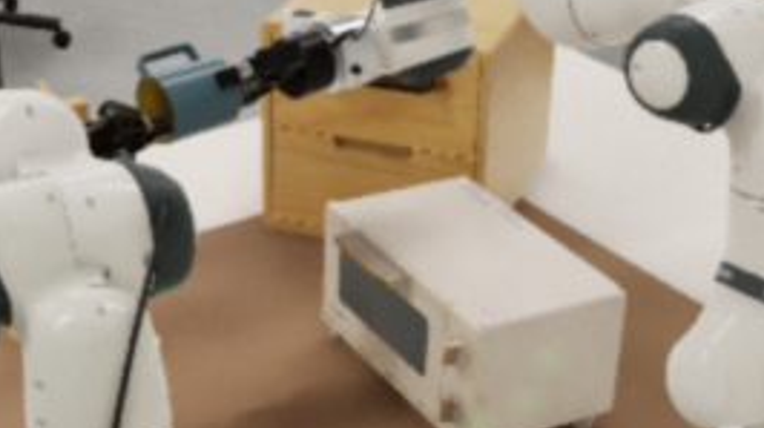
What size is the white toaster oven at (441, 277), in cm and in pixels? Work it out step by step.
Actual size ~ 40.9 cm
Opposite edges: (359, 198), (591, 420)
Size in pixels = sqrt((591 - 359)**2 + (420 - 198)**2) = 321 px
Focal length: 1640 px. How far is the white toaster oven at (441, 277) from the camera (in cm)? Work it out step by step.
Distance = focal length * actual size / size in pixels = 1640 * 40.9 / 321 = 209.0 cm
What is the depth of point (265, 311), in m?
2.247
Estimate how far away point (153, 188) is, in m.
1.272
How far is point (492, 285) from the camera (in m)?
1.917
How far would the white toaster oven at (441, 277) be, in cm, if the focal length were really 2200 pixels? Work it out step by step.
Distance = focal length * actual size / size in pixels = 2200 * 40.9 / 321 = 280.3 cm
